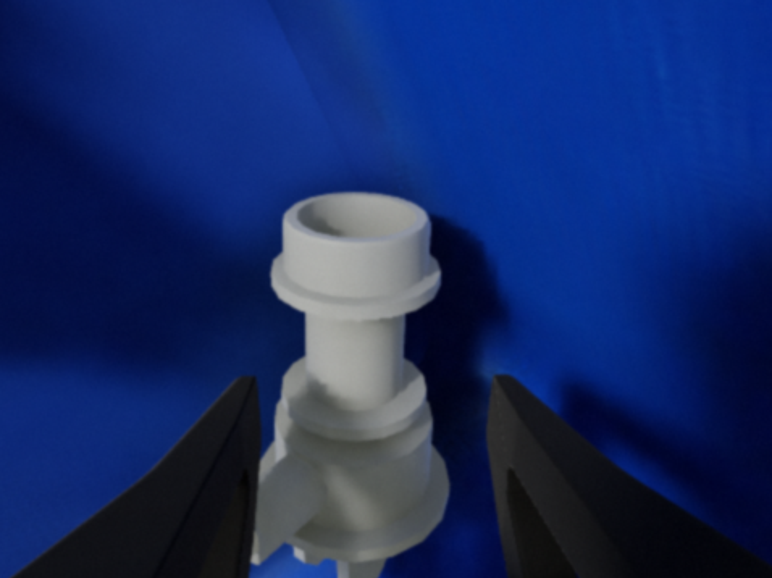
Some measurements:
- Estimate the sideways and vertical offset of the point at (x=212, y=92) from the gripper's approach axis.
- 2.7 centimetres to the left, 4.7 centimetres up
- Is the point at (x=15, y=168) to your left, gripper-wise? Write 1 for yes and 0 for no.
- 1
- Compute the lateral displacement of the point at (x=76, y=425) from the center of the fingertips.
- 5.6 centimetres to the left
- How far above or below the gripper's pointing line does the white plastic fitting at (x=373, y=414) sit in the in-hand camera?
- 0.8 centimetres down
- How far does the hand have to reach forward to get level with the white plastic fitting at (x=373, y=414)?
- 0.5 centimetres
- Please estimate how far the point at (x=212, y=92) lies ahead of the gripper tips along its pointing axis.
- 2.4 centimetres
